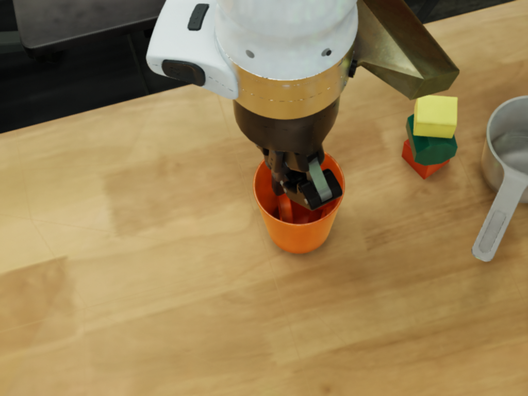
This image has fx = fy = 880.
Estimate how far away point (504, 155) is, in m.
0.834
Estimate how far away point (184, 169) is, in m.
0.841
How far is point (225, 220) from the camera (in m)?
0.815
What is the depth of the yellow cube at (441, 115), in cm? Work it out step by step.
Physical span ≈ 3.9 cm
Endpoints: (414, 114), (457, 117)
Span in pixels = √((457 − 414)² + (117 − 114)²) = 43 px
Depth = focal length × physical span / span in pixels = 880 × 3.9 / 43 = 79.8 cm
